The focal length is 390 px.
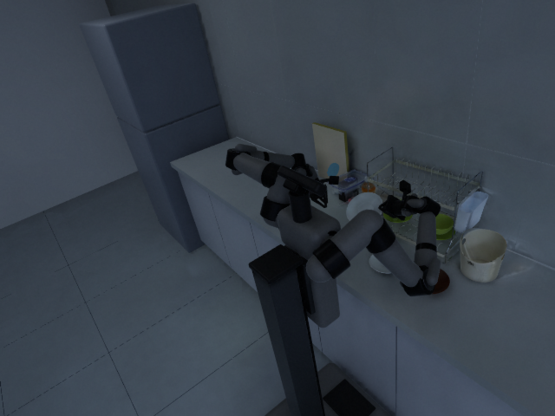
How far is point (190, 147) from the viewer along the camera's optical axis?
2921 mm

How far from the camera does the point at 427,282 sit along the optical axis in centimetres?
113.2

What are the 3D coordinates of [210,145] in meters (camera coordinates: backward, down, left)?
(-3.017, -0.491, 0.525)

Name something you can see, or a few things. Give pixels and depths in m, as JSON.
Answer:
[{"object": "cream rectangular board", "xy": [335, 149], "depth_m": 2.057}, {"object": "white cutlery holder", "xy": [473, 204], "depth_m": 1.531}, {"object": "cream bucket", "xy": [489, 254], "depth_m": 1.485}]

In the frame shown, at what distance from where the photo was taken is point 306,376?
1402mm

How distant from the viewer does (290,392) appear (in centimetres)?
145.0

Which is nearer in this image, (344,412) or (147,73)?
(344,412)

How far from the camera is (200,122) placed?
290.0 cm

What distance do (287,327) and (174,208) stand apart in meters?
2.018

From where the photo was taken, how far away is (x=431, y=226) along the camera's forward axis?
125.6 centimetres

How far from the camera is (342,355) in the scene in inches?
76.51

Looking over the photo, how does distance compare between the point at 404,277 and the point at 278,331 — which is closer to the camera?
the point at 404,277

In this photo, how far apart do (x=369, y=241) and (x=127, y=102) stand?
2.200 meters

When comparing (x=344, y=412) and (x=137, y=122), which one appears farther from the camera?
(x=137, y=122)

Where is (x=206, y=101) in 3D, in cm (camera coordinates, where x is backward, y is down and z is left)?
(-287.0, -78.9, 52.5)

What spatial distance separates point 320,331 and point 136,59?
2010mm

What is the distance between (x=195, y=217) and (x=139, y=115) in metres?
0.883

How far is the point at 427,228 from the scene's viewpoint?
4.111 feet
